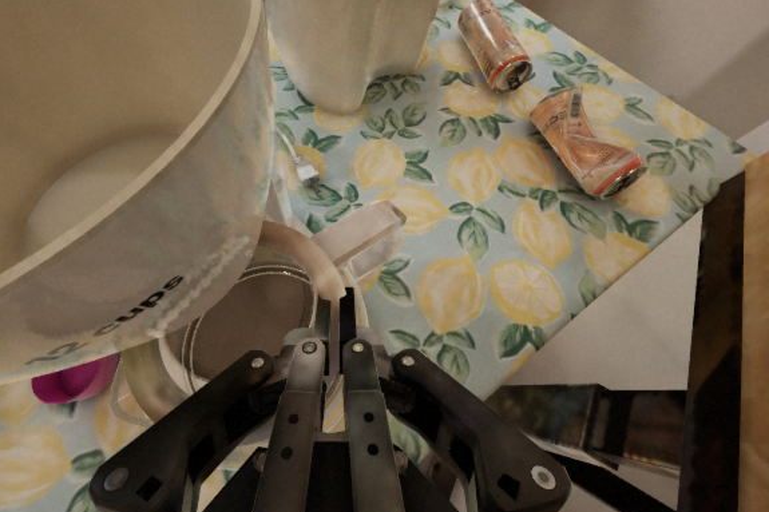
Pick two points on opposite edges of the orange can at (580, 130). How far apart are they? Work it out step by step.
True size ≈ 14.2 cm
Edge pixels: (552, 93), (624, 188)
Size in the image = √((624 − 552)² + (188 − 93)²) = 119 px
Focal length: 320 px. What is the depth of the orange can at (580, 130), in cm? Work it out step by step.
Distance from the camera = focal length × true size / size in the image = 320 × 14.2 / 119 = 38.2 cm
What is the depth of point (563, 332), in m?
1.06
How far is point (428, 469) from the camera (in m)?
0.90
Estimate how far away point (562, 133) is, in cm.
38.8
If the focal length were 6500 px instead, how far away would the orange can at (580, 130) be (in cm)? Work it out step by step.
Distance from the camera = focal length × true size / size in the image = 6500 × 14.2 / 119 = 775.6 cm
